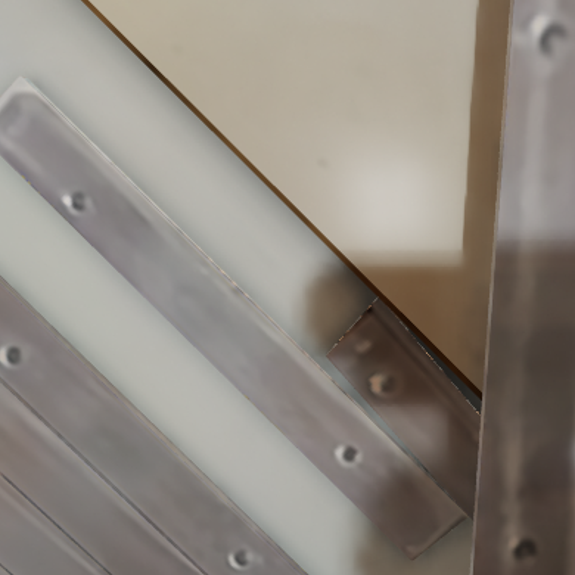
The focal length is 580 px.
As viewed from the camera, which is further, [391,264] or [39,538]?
[39,538]

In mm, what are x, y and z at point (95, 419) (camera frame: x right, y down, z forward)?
(-76, 55, 245)

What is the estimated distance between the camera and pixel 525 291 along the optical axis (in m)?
0.15

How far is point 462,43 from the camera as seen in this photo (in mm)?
206

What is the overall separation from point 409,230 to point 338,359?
5.7 cm

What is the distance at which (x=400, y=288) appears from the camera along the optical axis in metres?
0.21

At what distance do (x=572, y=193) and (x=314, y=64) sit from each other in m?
0.11

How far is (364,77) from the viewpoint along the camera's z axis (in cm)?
21.2

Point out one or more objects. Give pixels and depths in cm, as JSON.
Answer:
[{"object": "loose metal bar", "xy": [543, 482], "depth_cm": 14.7}]

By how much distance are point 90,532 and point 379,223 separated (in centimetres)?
17.5

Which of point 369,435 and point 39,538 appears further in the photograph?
point 39,538

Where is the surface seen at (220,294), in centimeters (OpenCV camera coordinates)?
(-2.5, 0.4, 23.3)

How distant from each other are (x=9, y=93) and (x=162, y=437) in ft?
0.46

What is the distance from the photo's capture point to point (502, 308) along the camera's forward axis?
0.482 ft

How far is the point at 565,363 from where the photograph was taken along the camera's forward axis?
145mm

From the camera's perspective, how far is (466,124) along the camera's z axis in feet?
0.68

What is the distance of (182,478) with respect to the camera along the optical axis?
0.790 feet
